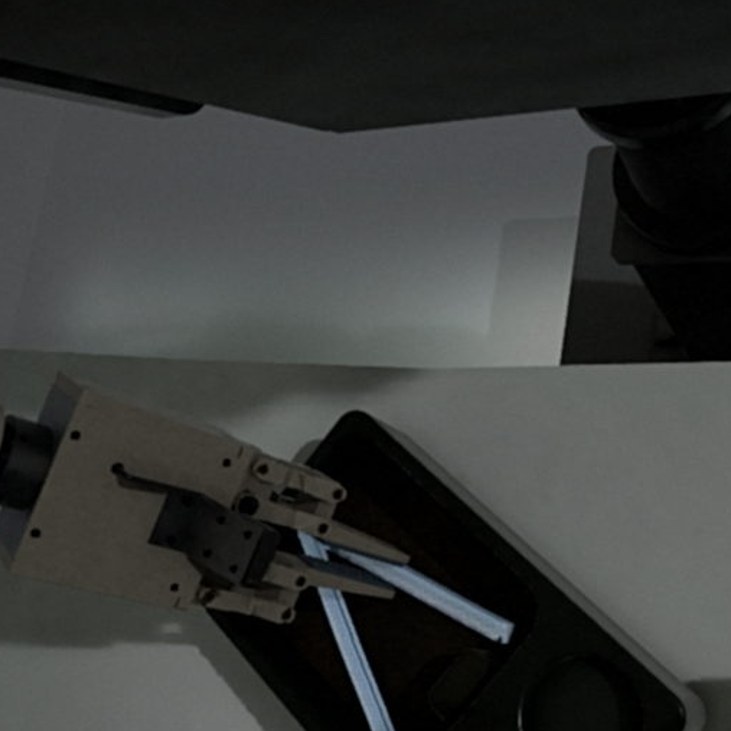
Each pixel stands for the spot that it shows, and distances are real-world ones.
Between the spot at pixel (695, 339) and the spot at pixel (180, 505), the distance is six hundred forty millimetres.
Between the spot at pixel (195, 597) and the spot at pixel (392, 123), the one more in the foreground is the spot at pixel (195, 597).
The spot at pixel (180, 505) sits four hundred twenty millimetres from the camera.
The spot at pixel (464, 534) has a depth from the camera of five hundred thirty-five millimetres.
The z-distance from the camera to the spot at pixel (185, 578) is four hundred thirty millimetres.
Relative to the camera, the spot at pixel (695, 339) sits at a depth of nine hundred twelve millimetres.
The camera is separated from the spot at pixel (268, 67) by three hundred eighty-two millimetres.
